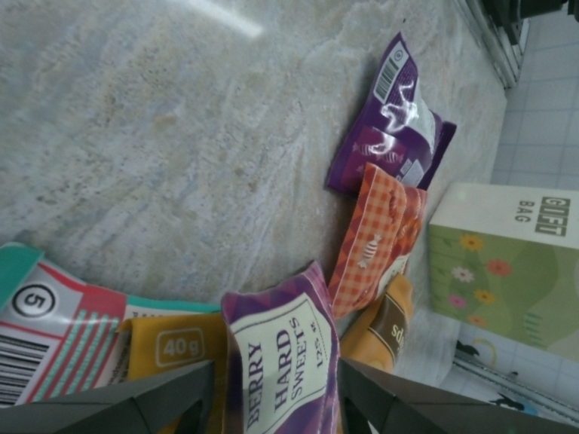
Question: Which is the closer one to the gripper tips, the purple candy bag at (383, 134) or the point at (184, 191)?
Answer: The point at (184, 191).

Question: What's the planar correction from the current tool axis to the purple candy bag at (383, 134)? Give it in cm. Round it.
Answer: Right by 8 cm, up by 13 cm.

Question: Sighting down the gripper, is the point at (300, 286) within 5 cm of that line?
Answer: Yes.

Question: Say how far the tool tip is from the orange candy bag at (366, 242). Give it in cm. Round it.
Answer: 16 cm.

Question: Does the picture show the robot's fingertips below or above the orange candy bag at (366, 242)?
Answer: Below.

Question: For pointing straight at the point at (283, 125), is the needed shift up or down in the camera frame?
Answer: Up.

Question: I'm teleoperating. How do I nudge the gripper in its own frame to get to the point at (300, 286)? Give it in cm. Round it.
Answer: Right by 1 cm, up by 2 cm, forward by 6 cm.

